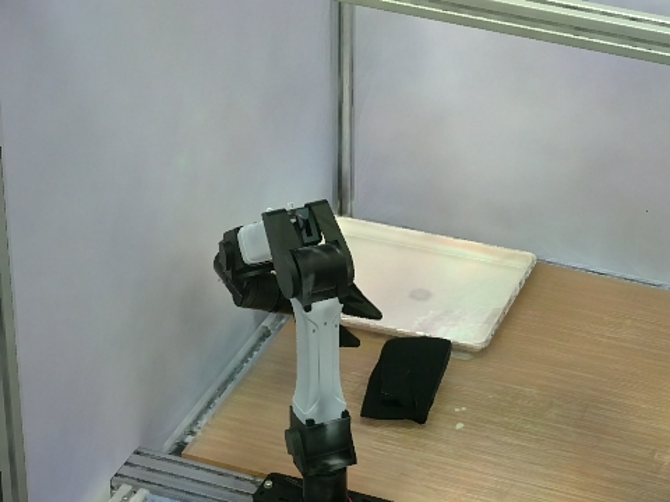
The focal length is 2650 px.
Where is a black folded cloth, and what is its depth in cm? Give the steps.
Pixel: (392, 378)
Edge pixels: (374, 367), (438, 389)
Apparent span = √((438 − 374)² + (389 − 367)²) = 68 px
Physical span ≈ 10.6 cm
Distance from the camera = focal length × physical span / apparent span = 2650 × 10.6 / 68 = 413.1 cm
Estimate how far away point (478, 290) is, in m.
4.272
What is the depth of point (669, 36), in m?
2.886
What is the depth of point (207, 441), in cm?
391.2
